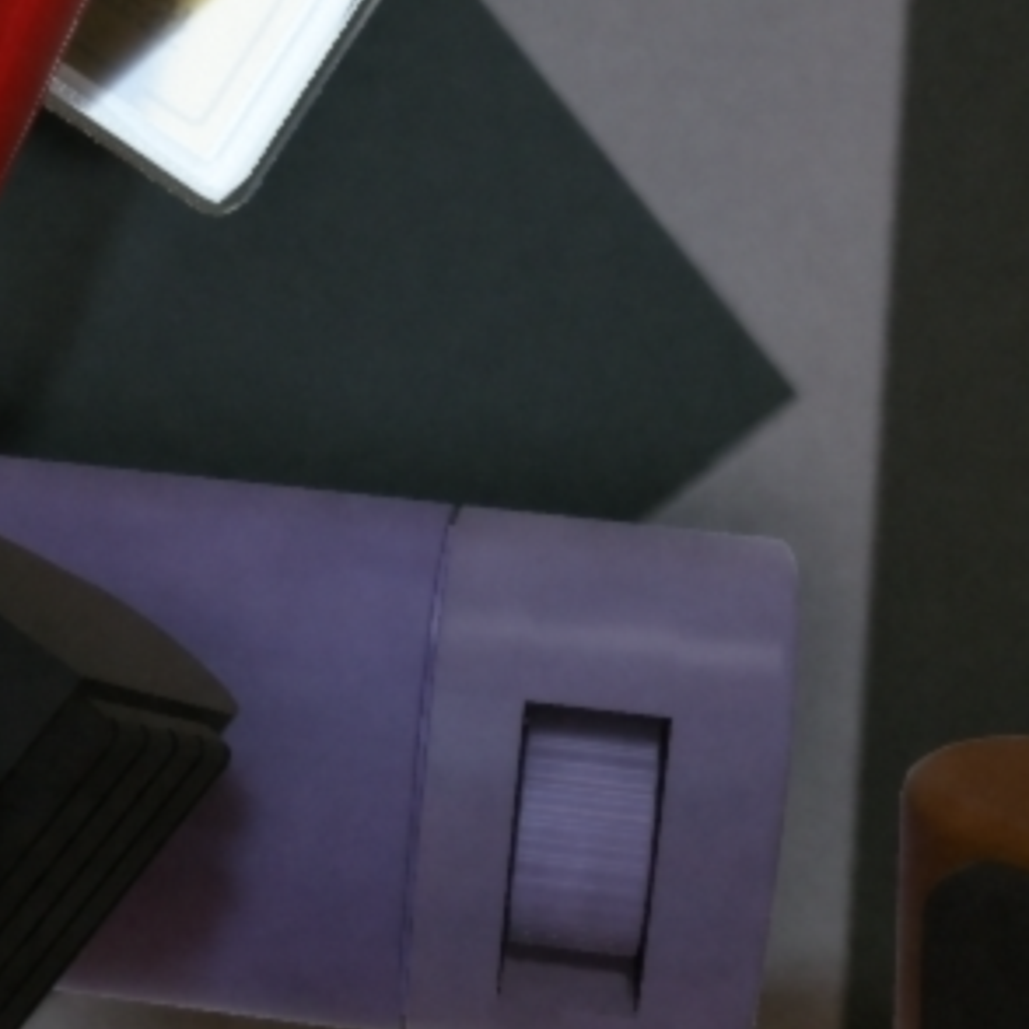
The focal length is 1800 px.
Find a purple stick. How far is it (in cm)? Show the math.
Pixel: (628, 813)
Endpoints: (416, 773), (783, 812)
Apparent size = √((783 - 416)² + (812 - 773)²) = 369 px
Actual size ≈ 2.4 cm
Distance = focal length × actual size / apparent size = 1800 × 2.4 / 369 = 11.7 cm
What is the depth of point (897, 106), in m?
0.131
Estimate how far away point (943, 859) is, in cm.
9.2
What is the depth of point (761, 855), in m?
0.119
